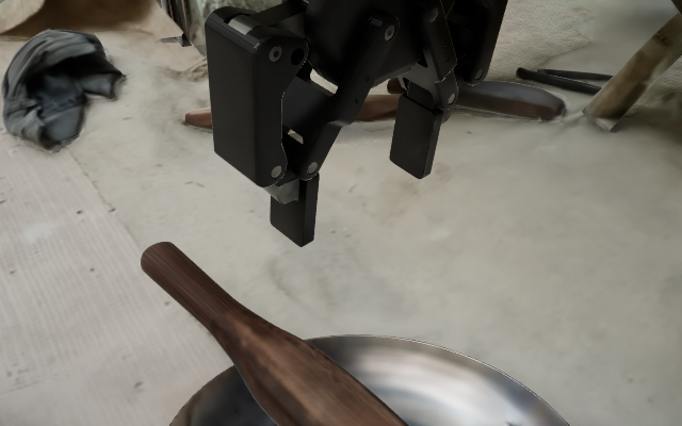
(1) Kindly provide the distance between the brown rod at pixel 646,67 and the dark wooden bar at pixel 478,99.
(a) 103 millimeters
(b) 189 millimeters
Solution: b
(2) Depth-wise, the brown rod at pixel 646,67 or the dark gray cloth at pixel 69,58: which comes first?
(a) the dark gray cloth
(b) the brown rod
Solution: b
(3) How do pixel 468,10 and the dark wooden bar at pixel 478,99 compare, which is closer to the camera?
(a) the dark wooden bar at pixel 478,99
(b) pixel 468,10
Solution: b
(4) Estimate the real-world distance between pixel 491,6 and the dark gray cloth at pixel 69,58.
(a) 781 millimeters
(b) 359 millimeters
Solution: a
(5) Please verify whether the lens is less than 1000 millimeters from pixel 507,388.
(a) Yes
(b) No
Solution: a
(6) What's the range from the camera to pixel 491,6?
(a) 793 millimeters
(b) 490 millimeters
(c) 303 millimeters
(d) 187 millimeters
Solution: c
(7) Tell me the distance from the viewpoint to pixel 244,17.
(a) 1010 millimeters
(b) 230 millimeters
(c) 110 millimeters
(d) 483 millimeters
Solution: b
